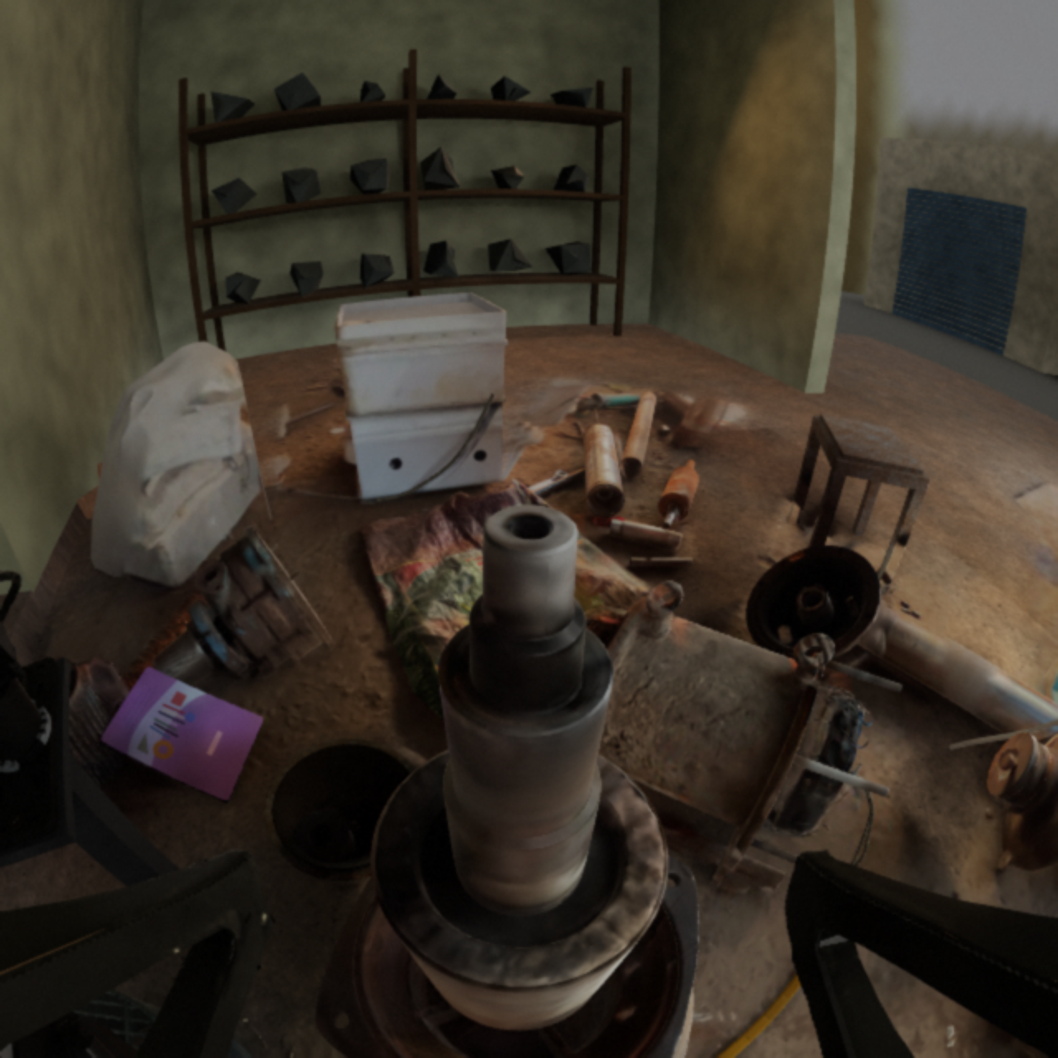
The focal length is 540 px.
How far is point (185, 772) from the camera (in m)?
0.65
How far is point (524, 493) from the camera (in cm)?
139.2
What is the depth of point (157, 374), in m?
0.93
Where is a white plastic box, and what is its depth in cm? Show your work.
Pixel: (417, 443)
Opposite edges: (345, 403), (503, 388)
Size in the image = √((503 − 345)² + (403 − 388)²) = 159 px
Real size ≈ 41.1 cm
Depth = focal length × real size / size in the image = 540 × 41.1 / 159 = 139.6 cm
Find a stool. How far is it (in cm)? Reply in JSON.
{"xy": [865, 440], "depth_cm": 106.0}
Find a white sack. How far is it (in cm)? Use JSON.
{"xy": [181, 467], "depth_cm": 100.4}
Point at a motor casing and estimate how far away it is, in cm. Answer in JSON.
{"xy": [714, 705], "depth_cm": 52.0}
